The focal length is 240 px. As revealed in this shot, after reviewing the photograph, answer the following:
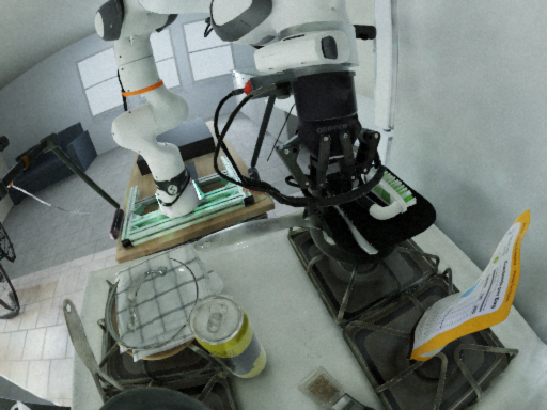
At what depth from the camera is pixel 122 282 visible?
33.6 centimetres

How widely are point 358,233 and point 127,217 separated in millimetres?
879

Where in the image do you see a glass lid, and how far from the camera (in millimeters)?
(166, 314), 285 millimeters

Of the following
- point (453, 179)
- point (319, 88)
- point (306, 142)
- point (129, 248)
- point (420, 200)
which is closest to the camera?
point (319, 88)

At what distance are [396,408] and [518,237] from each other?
0.854 feet

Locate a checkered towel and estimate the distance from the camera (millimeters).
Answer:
(213, 285), 341 millimeters

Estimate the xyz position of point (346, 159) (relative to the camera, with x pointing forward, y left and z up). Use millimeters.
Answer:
(278, -88, 54)

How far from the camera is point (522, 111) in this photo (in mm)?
199

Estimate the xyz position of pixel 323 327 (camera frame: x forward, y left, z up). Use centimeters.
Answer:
(32.1, -7.3, -18.1)

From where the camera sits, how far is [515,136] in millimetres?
227

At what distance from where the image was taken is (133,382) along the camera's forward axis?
0.822ft

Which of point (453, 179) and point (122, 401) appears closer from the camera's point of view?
point (122, 401)

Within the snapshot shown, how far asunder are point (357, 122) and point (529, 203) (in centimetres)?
32.0

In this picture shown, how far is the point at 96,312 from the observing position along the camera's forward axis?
356mm

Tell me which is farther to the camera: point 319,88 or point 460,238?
point 460,238

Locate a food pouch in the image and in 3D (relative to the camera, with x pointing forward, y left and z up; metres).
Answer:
(498, 289), at (0.119, -0.171, -0.065)

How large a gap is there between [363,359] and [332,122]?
0.32 metres

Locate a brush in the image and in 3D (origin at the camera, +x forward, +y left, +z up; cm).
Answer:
(388, 188), at (31.2, -16.1, 2.3)

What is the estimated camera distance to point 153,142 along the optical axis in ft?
2.09

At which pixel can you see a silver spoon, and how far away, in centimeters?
(358,237), 27.6 centimeters

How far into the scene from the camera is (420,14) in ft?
0.98

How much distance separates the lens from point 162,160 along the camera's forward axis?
680mm

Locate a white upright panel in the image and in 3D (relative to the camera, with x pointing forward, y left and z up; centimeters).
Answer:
(385, 100), at (50.5, -27.0, 25.2)
